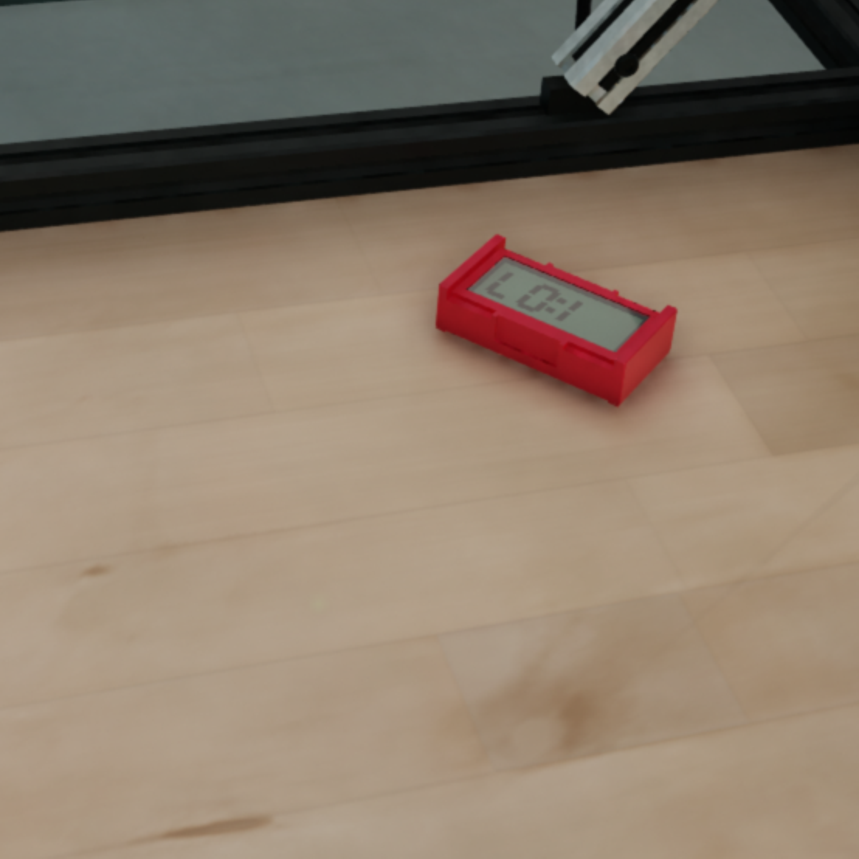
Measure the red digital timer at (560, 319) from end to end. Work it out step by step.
Actual size ≈ 6.6 cm
Edge pixels: (451, 272), (658, 362)
Apparent size = sqrt((658 - 451)^2 + (362 - 272)^2) = 226 px
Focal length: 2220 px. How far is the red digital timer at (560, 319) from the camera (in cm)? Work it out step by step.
Depth = focal length * actual size / apparent size = 2220 * 6.6 / 226 = 64.8 cm
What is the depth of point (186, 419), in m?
0.613
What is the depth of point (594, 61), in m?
0.706
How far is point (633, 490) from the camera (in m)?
0.609
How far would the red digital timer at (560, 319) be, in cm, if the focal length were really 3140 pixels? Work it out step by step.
Depth = focal length * actual size / apparent size = 3140 * 6.6 / 226 = 91.7 cm
